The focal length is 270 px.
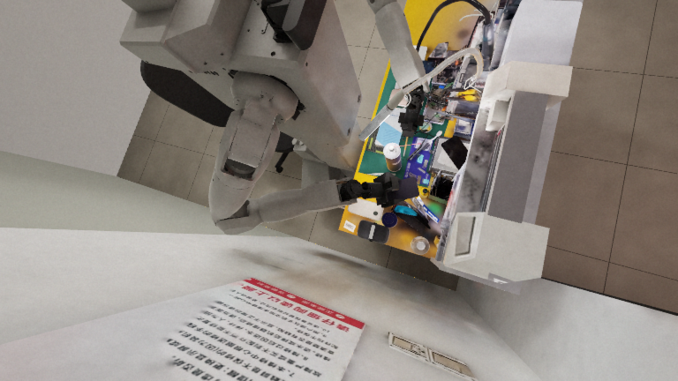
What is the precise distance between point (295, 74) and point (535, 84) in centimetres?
57.3

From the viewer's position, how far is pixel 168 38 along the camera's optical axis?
1.528ft

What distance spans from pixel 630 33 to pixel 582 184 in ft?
3.499

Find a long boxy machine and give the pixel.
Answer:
[478, 222]

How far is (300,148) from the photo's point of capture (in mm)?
1424

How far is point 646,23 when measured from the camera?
1.713 m

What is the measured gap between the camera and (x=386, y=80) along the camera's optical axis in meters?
1.280

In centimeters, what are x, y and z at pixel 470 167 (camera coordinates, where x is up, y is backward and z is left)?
(6.5, -74.0, -36.5)

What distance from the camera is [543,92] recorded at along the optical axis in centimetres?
63.3

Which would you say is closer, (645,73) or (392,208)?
(392,208)

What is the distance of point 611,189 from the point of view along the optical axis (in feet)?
5.244

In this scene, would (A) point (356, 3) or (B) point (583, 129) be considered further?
(A) point (356, 3)

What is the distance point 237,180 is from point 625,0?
8.937 feet

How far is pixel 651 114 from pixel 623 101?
0.520 feet

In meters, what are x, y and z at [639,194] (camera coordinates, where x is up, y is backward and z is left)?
(-0.023, -1.560, -1.763)

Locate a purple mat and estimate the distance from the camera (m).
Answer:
(410, 165), 1.176 m

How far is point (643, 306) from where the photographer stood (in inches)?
16.36

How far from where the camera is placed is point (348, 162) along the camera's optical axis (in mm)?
1163

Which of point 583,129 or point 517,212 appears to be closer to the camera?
point 517,212
